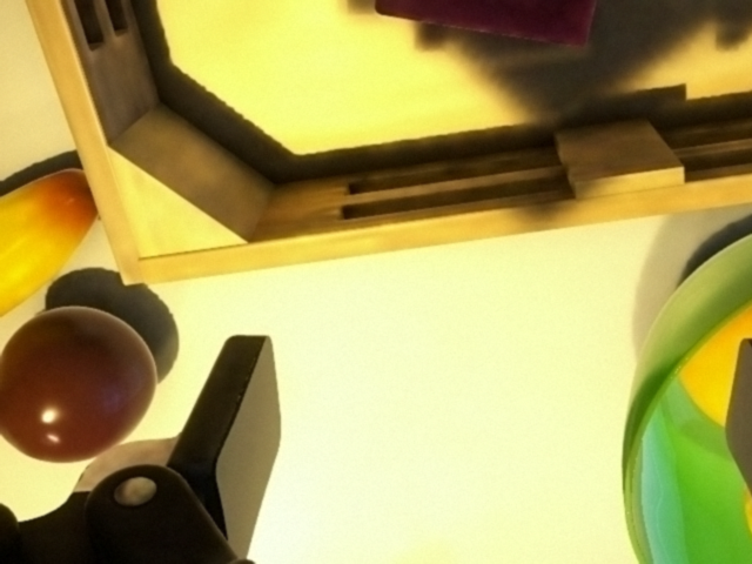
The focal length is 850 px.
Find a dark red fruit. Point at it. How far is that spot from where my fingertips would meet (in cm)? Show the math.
Where the fingertips would meet: at (500, 355), depth ≈ 15.6 cm
Dark red fruit: at (81, 384), depth ≈ 27.3 cm
Forward = object depth - fingertip depth = 27.3 - 15.6 = 11.7 cm
Right of the fingertips ≈ -12.7 cm
Down from the fingertips ≈ 1.9 cm
Straight-line distance = sqrt(forward^2 + right^2 + down^2) = sqrt(11.7^2 + (-12.7)^2 + 1.9^2) = 17.4 cm
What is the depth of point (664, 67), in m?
0.271
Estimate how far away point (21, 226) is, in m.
0.266
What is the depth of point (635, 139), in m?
0.260
